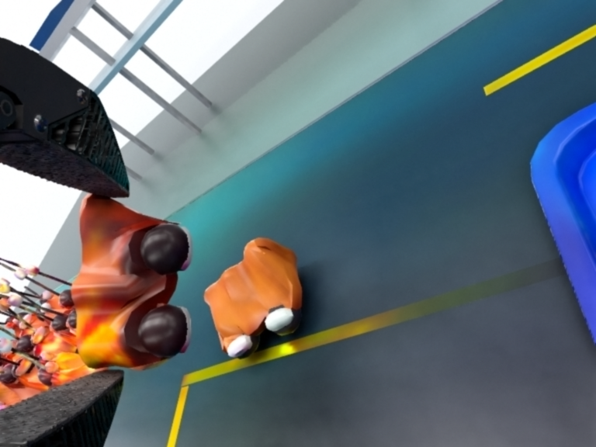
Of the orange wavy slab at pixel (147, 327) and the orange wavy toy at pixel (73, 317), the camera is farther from the orange wavy toy.
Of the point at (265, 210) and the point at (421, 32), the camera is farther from the point at (421, 32).
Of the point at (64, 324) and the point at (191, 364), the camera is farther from the point at (64, 324).
